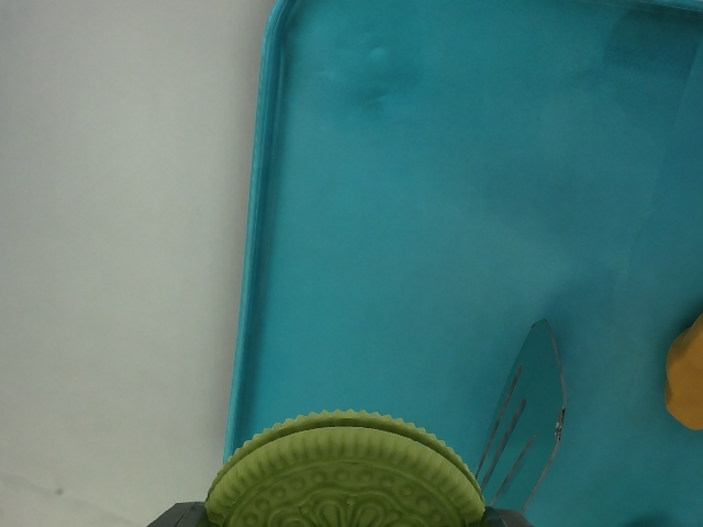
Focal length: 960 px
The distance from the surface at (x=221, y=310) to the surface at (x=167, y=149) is 4.7 cm.
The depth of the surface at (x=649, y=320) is 25.3 cm.
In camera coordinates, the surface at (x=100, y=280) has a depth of 25.7 cm.
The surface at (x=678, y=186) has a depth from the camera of 23.6 cm.
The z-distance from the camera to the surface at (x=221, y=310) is 26.0 cm.
